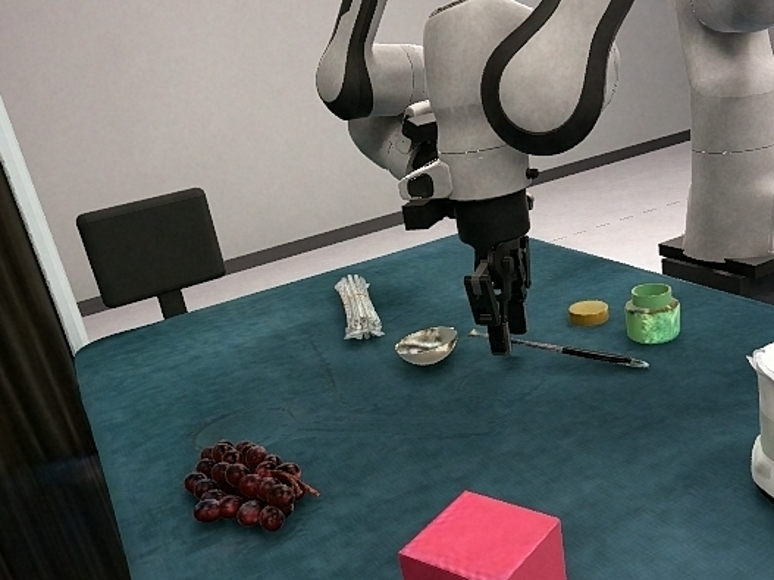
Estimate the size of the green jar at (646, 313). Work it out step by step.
Actual size ≈ 5.6 cm
Edge pixels: (626, 313), (679, 313)
Size in the image = 679 - 626 = 53 px
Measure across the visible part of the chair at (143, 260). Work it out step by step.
Actual size ≈ 25.6 cm
Edge pixels: (94, 274), (218, 240)
Size in the image = √((218 - 94)² + (274 - 240)²) = 129 px
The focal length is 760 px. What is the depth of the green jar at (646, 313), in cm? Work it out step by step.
Distance = focal length × actual size / size in the image = 760 × 5.6 / 53 = 80.3 cm
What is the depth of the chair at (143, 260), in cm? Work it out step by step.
Distance = focal length × actual size / size in the image = 760 × 25.6 / 129 = 150.8 cm
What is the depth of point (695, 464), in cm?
61.1
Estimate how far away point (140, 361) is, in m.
1.025
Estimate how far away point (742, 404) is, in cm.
68.5
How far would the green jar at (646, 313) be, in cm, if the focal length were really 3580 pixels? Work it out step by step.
Distance = focal length × actual size / size in the image = 3580 × 5.6 / 53 = 378.3 cm
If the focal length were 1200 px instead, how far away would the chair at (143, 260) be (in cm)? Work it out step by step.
Distance = focal length × actual size / size in the image = 1200 × 25.6 / 129 = 238.1 cm
